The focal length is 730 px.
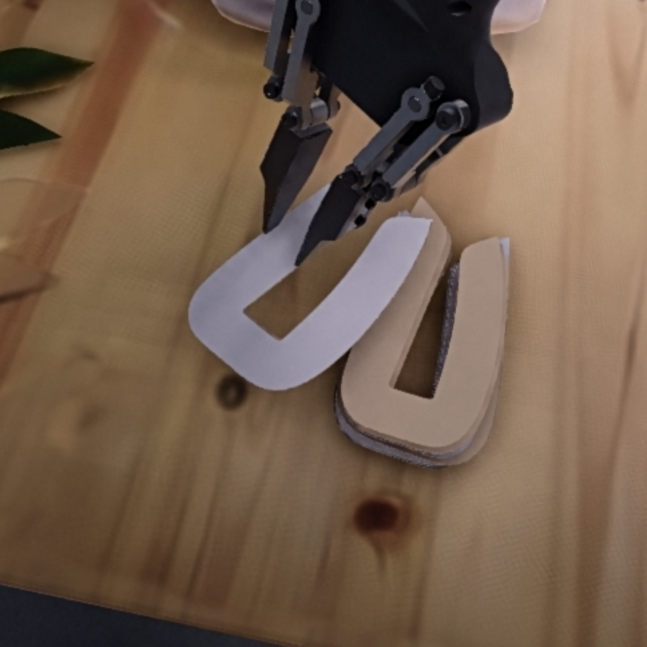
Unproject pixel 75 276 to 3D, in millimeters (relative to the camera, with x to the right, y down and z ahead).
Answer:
(-124, -24, 372)

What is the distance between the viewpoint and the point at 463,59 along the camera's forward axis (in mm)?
227

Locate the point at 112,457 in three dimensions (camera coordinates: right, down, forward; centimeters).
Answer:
(-9.5, 6.1, 34.0)

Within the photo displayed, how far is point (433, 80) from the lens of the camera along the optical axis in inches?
9.09

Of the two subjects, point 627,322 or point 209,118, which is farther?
point 209,118

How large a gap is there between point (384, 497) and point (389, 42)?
0.667 ft

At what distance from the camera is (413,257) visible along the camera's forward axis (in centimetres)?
33.6

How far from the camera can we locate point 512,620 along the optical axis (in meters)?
0.33

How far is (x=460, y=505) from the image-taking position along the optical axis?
345 mm

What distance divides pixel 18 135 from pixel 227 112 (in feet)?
0.37

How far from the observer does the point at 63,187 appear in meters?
0.39

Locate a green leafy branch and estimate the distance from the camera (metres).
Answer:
[47,72], 0.411 metres

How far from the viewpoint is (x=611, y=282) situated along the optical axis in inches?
15.70

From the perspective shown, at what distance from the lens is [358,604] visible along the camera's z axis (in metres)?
0.33

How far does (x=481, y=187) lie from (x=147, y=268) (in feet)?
0.63

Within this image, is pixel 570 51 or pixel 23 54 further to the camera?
pixel 570 51

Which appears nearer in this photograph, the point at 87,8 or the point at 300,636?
the point at 300,636

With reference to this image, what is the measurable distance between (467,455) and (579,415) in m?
0.07
